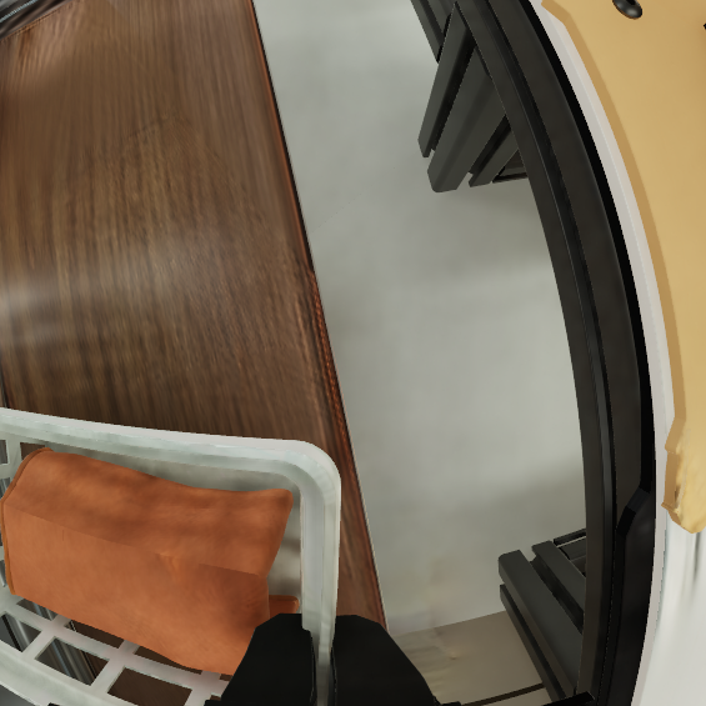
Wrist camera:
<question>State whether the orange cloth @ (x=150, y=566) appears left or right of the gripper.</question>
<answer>Left</answer>
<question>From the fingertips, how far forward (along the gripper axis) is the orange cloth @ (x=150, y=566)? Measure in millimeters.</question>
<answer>16mm</answer>
